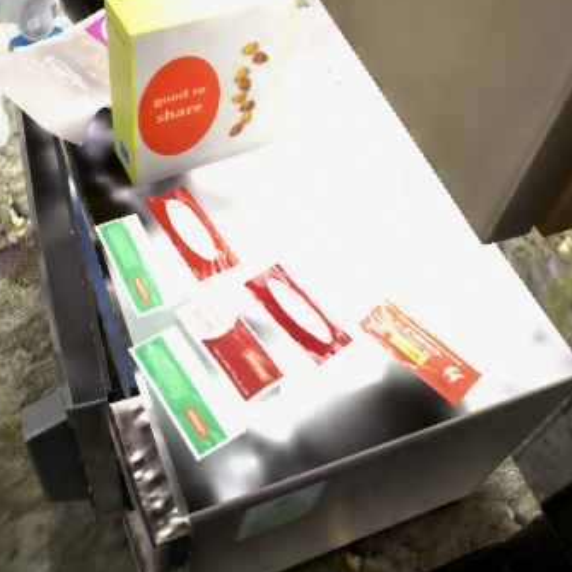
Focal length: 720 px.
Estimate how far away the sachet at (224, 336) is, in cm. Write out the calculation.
Actual size ~ 8.6 cm
Edges: (196, 299), (266, 392)
Size in pixels = sqrt((266 - 196)**2 + (392 - 299)**2) = 116 px
Distance from the camera = focal length * actual size / size in pixels = 720 * 8.6 / 116 = 53.4 cm
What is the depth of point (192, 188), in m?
0.600
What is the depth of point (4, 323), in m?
0.820
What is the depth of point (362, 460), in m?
0.475
